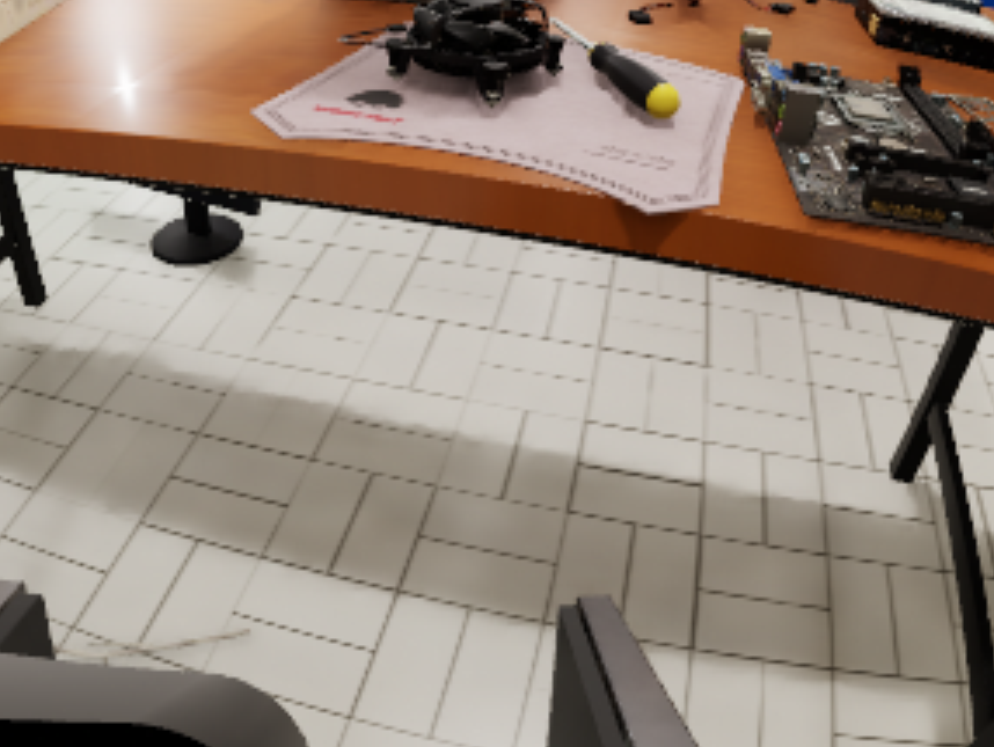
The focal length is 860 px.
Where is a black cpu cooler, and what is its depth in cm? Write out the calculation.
Position in the image: (523, 50)
Opposite edges: (407, 37), (559, 59)
Size in pixels = √((559 − 407)² + (59 − 37)²) = 154 px
Actual size ≈ 10.0 cm
Depth = focal length × actual size / size in pixels = 860 × 10.0 / 154 = 55.8 cm
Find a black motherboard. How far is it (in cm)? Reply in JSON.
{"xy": [832, 168], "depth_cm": 44.6}
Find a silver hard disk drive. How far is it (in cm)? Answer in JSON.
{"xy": [922, 33], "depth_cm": 64.7}
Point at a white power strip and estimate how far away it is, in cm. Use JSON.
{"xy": [8, 12], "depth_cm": 67.5}
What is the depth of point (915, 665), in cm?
97.3
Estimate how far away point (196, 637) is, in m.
1.052
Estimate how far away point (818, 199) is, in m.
0.415
